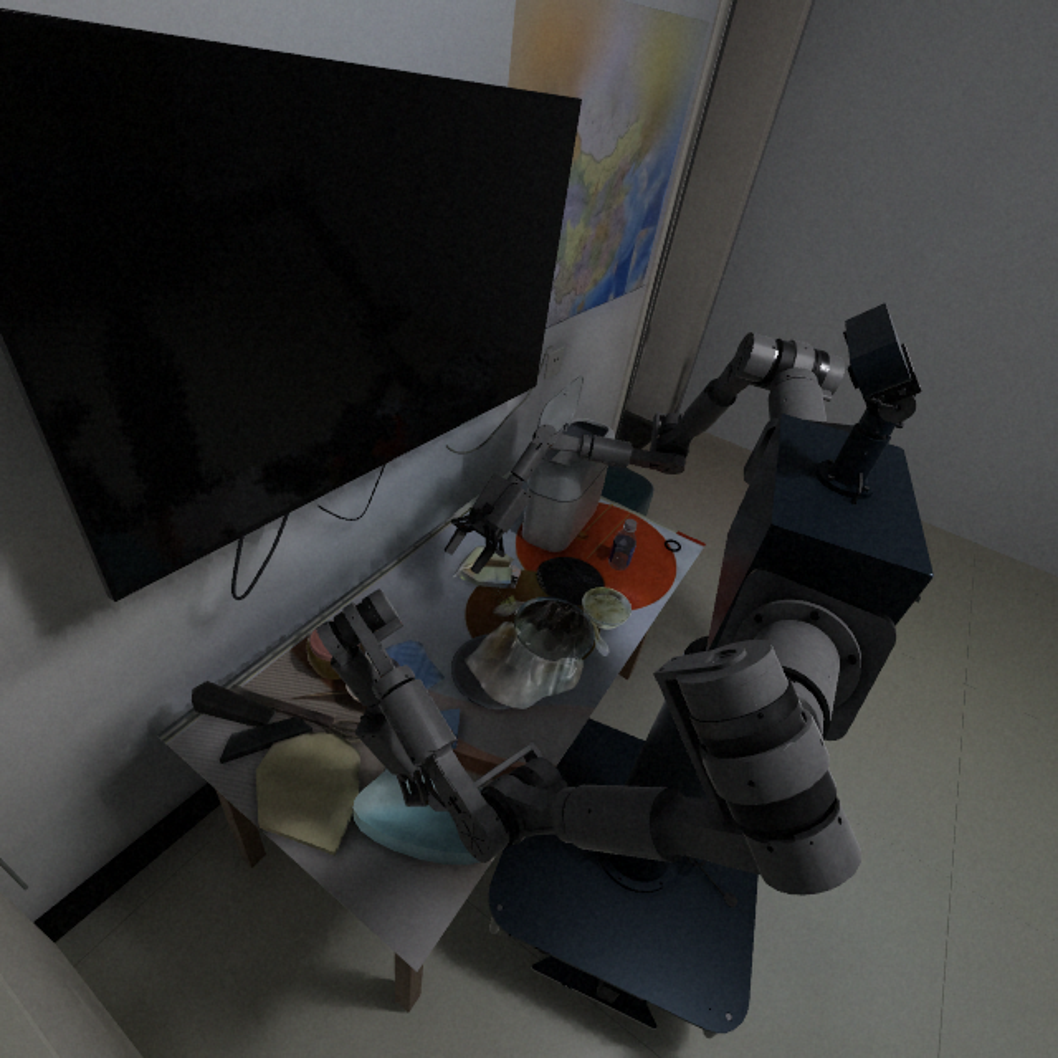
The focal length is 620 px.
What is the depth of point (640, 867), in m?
1.239
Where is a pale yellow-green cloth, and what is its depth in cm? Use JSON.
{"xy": [295, 799], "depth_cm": 102.2}
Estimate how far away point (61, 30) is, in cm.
54.6
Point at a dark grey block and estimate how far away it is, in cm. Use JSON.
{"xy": [258, 714], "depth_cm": 112.0}
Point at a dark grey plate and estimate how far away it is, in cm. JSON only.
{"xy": [467, 683], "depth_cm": 125.4}
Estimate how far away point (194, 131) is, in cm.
67.2
